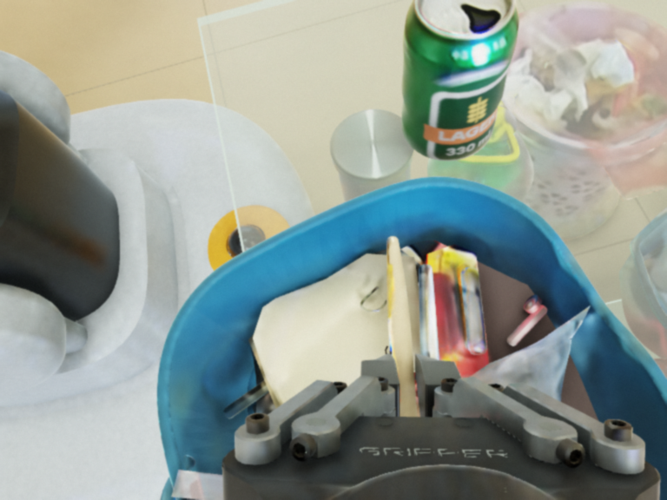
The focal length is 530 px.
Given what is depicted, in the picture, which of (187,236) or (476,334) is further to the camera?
(187,236)

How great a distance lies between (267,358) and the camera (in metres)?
0.289

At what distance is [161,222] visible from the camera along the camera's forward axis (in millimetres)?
548

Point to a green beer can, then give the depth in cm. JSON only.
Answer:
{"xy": [473, 74], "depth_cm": 29.7}

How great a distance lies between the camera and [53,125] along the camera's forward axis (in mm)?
474

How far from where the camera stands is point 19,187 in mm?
371

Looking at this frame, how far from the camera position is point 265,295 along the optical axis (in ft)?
0.992

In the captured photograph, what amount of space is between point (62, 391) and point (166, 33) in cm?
83.5

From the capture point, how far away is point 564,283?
0.264m

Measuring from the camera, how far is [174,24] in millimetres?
1098

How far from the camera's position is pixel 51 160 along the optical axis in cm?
41.8

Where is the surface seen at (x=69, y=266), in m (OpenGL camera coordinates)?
(-0.211, -0.013, -0.419)

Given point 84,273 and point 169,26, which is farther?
point 169,26

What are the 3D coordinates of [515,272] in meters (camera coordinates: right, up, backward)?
(0.103, -0.013, -0.299)

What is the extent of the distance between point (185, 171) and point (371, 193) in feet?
1.294

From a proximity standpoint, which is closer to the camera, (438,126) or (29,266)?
(438,126)

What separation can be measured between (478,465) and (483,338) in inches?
6.30

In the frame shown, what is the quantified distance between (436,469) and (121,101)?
1.087 m
